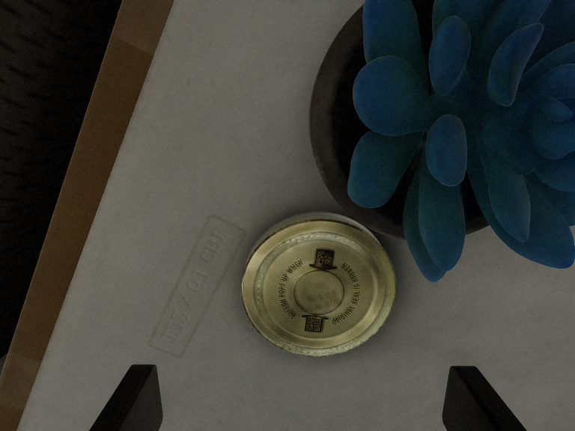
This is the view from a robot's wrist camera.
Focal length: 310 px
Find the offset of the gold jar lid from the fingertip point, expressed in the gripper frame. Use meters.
right: 0.010 m, up: 0.002 m, forward: 0.029 m
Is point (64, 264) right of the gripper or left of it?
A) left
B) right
A) left
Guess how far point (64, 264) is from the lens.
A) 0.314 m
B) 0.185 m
B) 0.185 m
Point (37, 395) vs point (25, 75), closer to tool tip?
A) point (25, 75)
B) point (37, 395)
B) point (37, 395)
